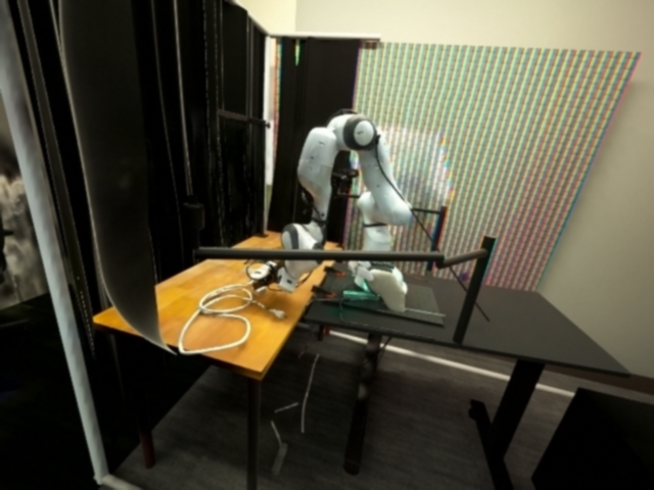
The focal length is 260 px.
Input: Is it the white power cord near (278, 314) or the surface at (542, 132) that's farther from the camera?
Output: Probably the surface at (542, 132).
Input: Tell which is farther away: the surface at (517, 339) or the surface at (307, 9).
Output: The surface at (307, 9) is more distant.
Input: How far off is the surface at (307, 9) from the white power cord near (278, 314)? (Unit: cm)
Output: The distance is about 185 cm.
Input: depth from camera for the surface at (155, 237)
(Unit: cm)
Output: It's roughly 112 cm from the lens.
